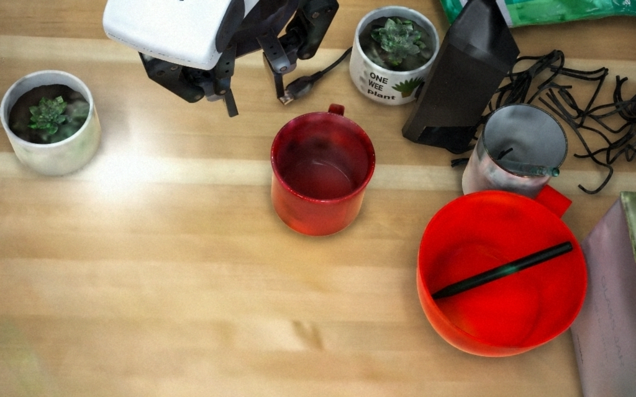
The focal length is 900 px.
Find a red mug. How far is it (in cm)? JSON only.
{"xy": [323, 201], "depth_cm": 73.5}
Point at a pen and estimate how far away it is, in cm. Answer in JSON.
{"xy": [558, 250], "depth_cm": 73.5}
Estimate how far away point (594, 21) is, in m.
0.946
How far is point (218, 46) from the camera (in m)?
0.475
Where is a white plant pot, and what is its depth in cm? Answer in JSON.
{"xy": [67, 131], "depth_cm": 79.6}
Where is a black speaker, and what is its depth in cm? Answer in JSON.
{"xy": [478, 28], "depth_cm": 71.9}
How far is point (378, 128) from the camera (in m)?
0.865
